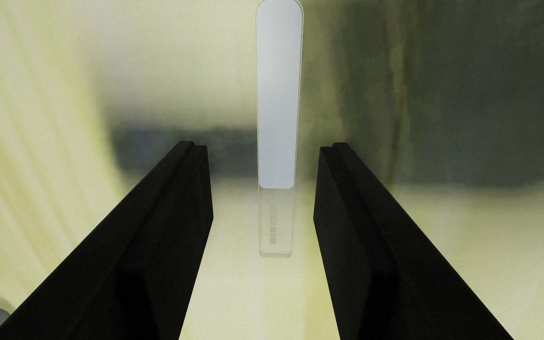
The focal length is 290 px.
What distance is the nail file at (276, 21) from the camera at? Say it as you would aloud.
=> Three inches
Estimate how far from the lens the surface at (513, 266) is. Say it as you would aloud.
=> Four inches
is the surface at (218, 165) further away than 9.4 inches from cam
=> No
